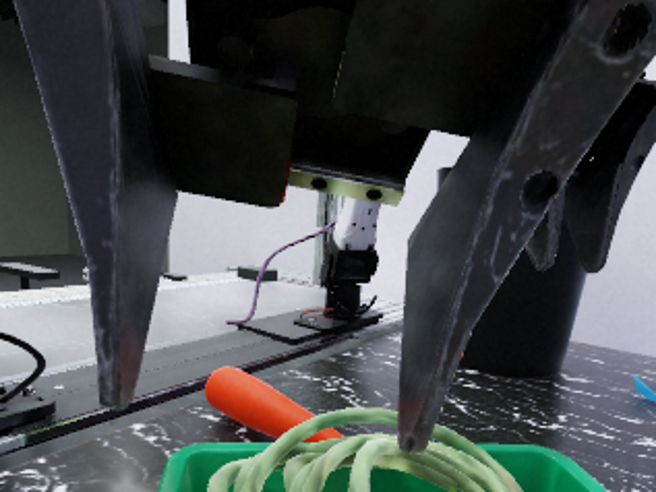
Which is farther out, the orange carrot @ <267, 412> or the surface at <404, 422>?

The orange carrot @ <267, 412>, by depth.

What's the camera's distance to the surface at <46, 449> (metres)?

Around 0.390 metres.

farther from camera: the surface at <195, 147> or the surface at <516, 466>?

It's the surface at <516, 466>.

